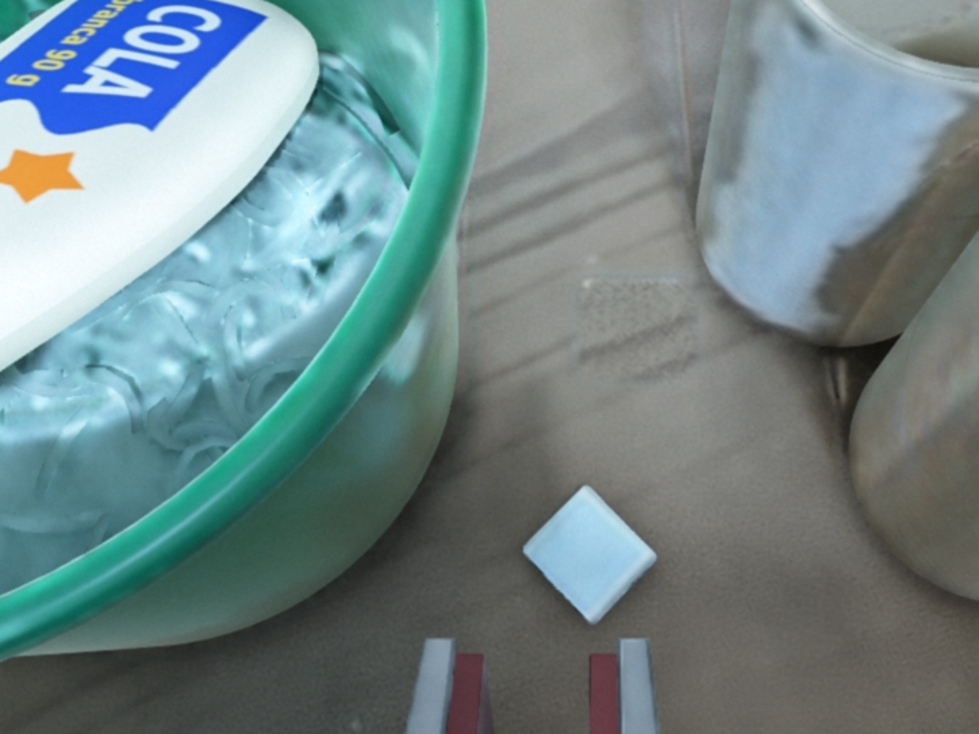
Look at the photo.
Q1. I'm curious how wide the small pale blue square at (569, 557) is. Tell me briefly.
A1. About 0.021 m across.

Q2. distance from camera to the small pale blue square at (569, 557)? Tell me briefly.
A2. Depth: 0.212 m.

